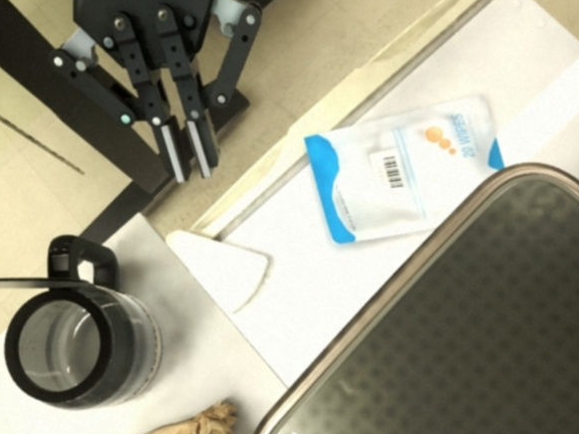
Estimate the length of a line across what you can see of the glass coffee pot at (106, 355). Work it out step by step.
Actual span ≈ 14.8 cm
Edge pixels: (6, 365), (120, 292)
Span in the image = √((120 - 6)² + (365 - 292)²) = 135 px
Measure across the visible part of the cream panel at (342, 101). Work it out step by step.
Actual span ≈ 4.5 cm
Edge pixels: (332, 90), (358, 119)
Span in the image = √((358 - 332)² + (119 - 90)²) = 39 px
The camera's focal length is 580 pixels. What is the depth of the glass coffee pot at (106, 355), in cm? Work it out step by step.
Distance = focal length · actual span / span in the image = 580 · 14.8 / 135 = 63.6 cm
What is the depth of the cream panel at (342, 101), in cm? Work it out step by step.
Distance = focal length · actual span / span in the image = 580 · 4.5 / 39 = 66.9 cm
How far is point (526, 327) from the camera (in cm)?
24.7
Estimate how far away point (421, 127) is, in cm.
62.7
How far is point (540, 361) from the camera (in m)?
0.245
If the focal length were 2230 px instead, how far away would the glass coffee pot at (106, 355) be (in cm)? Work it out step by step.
Distance = focal length · actual span / span in the image = 2230 · 14.8 / 135 = 244.5 cm
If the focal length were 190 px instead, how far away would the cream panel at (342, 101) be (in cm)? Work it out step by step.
Distance = focal length · actual span / span in the image = 190 · 4.5 / 39 = 21.9 cm
